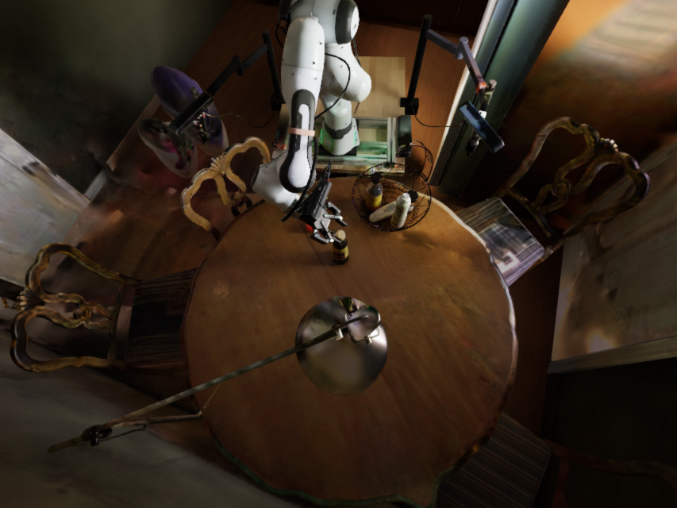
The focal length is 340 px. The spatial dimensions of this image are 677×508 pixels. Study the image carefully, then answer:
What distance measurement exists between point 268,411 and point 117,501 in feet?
1.704

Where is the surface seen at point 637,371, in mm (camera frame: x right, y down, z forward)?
(1106, 438, 1326)

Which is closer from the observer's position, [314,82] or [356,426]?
[314,82]

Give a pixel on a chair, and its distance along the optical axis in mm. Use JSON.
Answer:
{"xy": [161, 352], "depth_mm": 1490}

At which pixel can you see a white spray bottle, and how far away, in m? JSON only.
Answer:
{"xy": [399, 210], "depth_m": 1.271}

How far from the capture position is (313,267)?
134.0cm

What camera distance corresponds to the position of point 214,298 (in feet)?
4.247

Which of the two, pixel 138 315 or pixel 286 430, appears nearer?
pixel 286 430

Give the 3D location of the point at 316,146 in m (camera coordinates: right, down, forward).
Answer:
(-0.059, -0.275, 0.873)

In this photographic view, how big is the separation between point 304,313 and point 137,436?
0.668 metres

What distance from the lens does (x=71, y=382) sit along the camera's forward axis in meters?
1.388

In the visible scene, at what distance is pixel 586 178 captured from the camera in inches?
57.74

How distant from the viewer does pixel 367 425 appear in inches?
43.97

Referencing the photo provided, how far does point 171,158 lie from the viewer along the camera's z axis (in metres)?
2.038

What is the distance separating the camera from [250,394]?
1.158 meters

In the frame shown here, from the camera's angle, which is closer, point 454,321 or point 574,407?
point 454,321

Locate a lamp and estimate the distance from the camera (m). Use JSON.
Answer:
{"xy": [333, 338], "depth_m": 0.640}

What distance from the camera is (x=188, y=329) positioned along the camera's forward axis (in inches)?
49.18

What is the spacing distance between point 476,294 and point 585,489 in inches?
35.69

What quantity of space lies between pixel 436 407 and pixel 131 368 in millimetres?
1333
